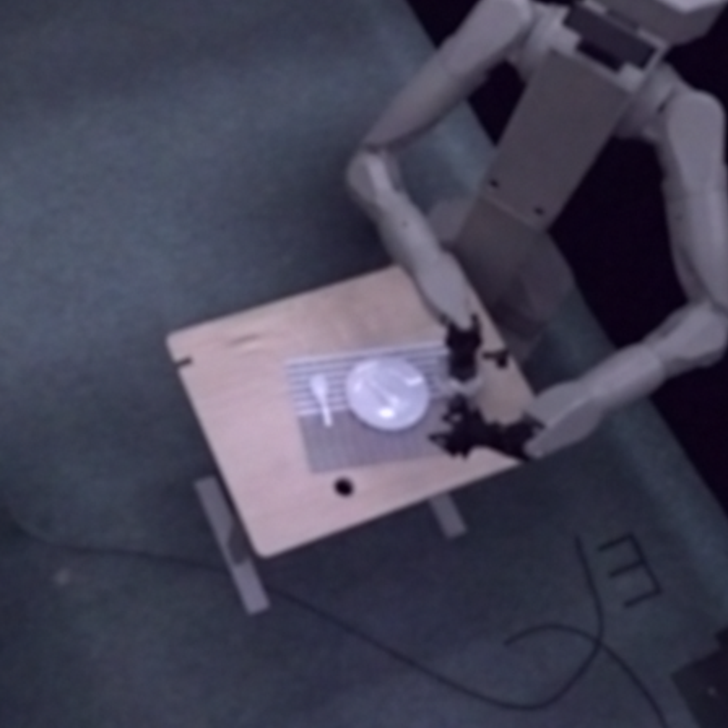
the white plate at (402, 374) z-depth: 2.29 meters
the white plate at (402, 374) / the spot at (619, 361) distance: 0.54 meters
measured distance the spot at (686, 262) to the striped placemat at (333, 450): 0.84 meters
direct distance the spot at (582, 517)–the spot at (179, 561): 1.26 meters
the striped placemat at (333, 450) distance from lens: 2.16 meters
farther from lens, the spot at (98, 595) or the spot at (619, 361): the spot at (98, 595)
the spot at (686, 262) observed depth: 2.04 meters
